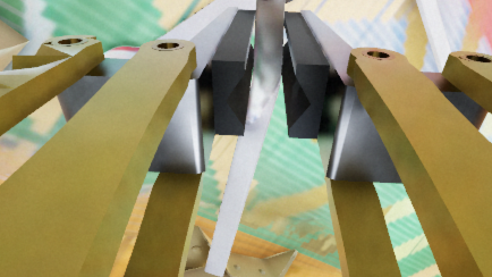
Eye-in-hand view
### how far ahead of the gripper tips is the long silver ring spanner near (x=429, y=7) along its axis
Report lengths in centimeters.
14.5 cm

### Is the long silver ring spanner near (x=429, y=7) left or right of the gripper, and by how much (centimeters)?
right by 14.3 cm

